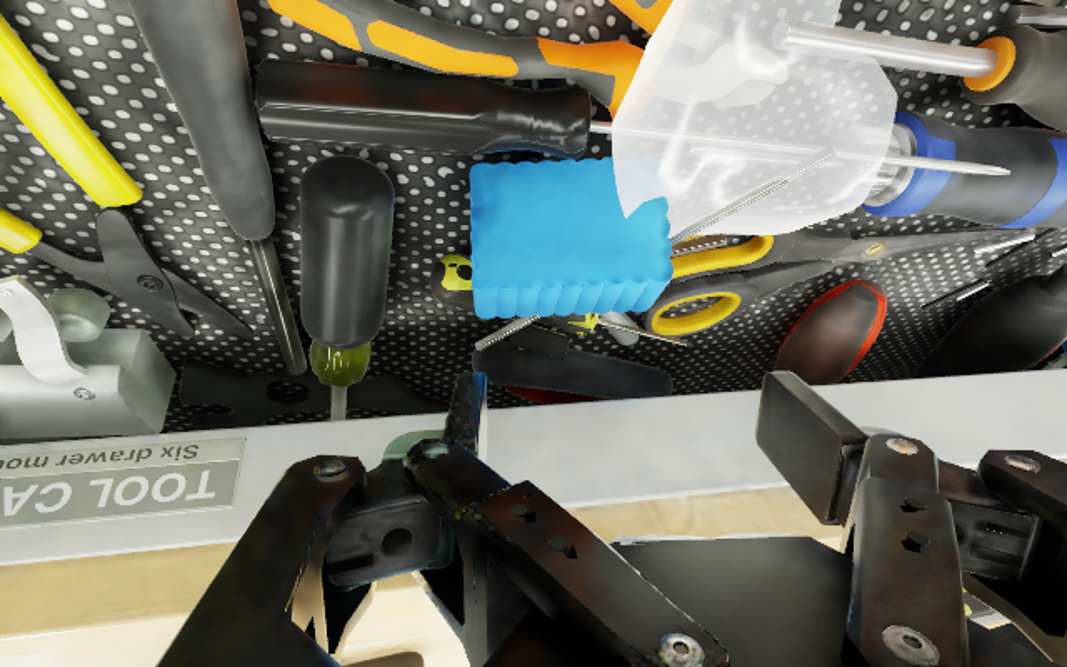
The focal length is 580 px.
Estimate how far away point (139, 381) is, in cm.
23.2
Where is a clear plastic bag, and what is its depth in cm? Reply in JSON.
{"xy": [732, 125], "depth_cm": 17.4}
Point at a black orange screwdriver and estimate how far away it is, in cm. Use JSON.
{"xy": [1022, 52], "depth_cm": 17.1}
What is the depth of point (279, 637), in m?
0.067
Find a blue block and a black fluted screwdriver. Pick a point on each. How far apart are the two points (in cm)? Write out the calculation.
Blue block: pixel (581, 235), depth ≈ 18.1 cm
Black fluted screwdriver: pixel (417, 102), depth ≈ 15.8 cm
Offset across the image ≈ 5.7 cm
Depth offset = 18.1 - 15.8 = 2.3 cm
Straight-line distance = √(offset across the image² + depth offset²) = √(5.7² + 2.3²) = 6.1 cm
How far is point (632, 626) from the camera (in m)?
0.065
